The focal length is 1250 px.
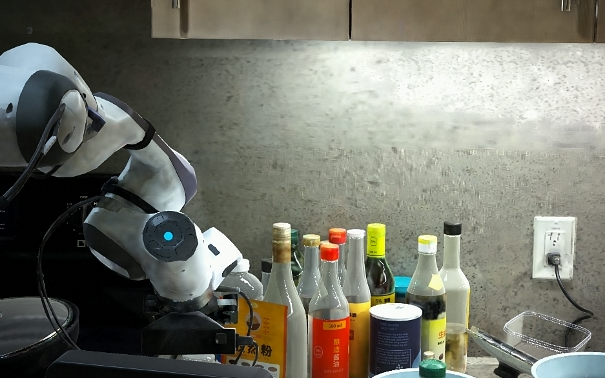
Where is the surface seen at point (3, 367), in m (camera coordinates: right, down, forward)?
(-0.439, 0.262, 1.840)

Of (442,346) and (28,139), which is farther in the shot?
(442,346)

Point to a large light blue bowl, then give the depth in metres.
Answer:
(547,367), 1.951 metres

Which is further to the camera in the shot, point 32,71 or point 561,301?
point 561,301

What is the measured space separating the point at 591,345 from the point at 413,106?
0.537m

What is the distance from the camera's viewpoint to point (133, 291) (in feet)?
7.089

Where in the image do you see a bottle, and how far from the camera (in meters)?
(323, 351), 2.028 meters

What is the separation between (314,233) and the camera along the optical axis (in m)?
2.236

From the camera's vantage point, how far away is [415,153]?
7.211ft

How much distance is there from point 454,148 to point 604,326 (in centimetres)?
42.0

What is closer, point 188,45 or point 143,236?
point 143,236

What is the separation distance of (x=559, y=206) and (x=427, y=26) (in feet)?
1.646

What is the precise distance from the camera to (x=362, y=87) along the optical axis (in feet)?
7.158

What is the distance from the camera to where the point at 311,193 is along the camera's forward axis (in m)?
2.222

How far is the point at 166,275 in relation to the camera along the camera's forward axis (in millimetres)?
1641

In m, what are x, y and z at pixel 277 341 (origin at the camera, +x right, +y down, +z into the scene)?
(-0.040, 0.242, 1.988)

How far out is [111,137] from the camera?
5.021 feet

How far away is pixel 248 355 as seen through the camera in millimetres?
2008

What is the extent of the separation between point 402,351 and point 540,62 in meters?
0.557
